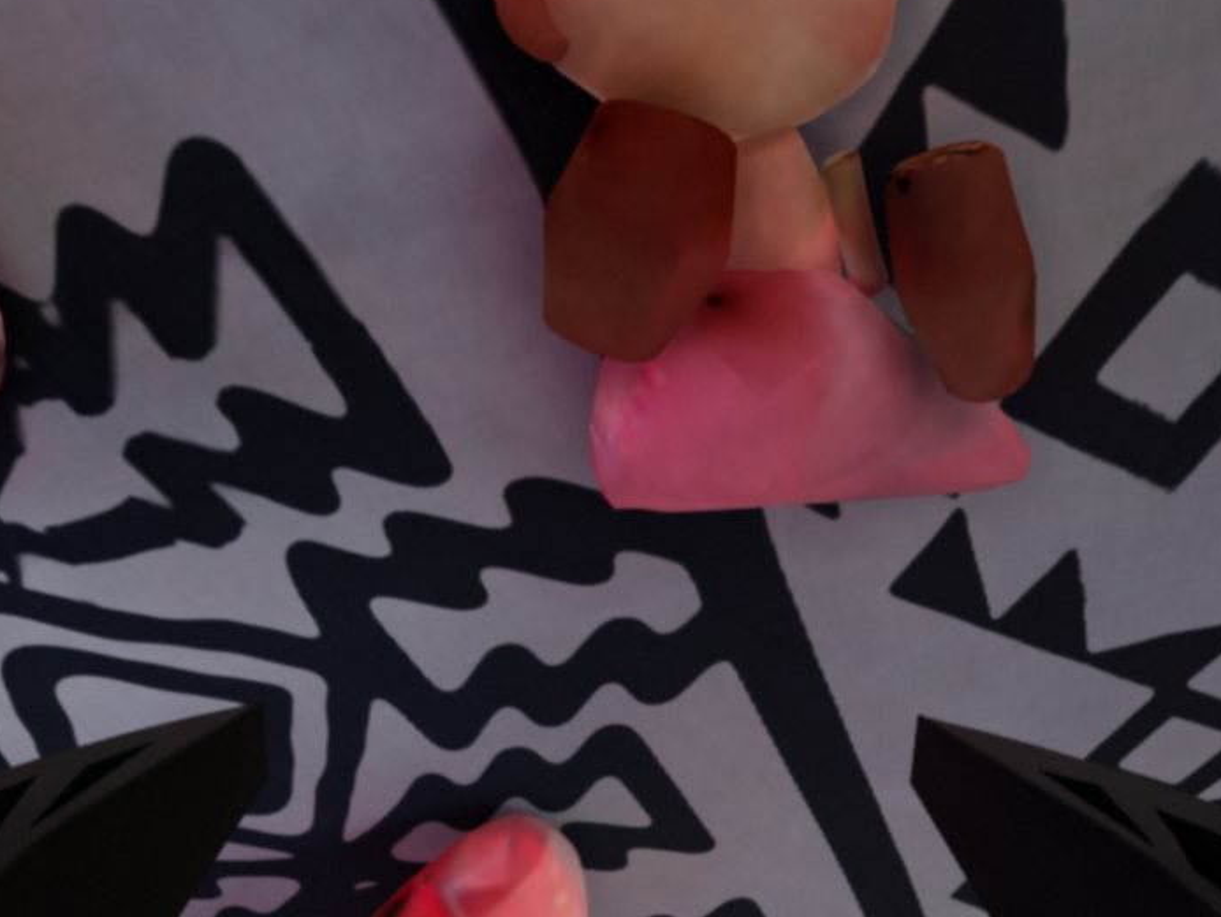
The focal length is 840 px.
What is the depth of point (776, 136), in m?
0.11
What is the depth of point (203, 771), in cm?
9.8
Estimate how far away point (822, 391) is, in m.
0.11
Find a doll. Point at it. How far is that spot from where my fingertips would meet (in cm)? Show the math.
Where the fingertips would meet: at (589, 786), depth ≈ 11.5 cm
Doll: at (676, 141), depth ≈ 9.8 cm
Forward = object depth − fingertip depth = 9.8 − 11.5 = -1.7 cm
Right of the fingertips ≈ 1.0 cm
Down from the fingertips ≈ -8.1 cm
Distance = √(forward² + right² + down²) = √((-1.7)² + 1.0² + (-8.1)²) = 8.3 cm
